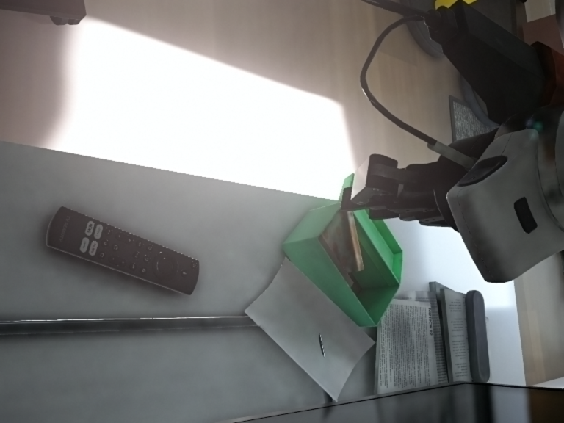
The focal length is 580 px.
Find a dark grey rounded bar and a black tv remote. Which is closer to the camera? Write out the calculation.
Dark grey rounded bar: at (482, 363), depth ~ 87.8 cm
Black tv remote: at (145, 264), depth ~ 56.1 cm
Compare the depths: 56.1 < 87.8
Closer to the camera: black tv remote
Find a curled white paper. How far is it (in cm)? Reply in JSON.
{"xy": [287, 314], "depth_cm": 67.9}
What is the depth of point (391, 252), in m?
0.818
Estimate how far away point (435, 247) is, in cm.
93.4
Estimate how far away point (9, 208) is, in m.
0.503
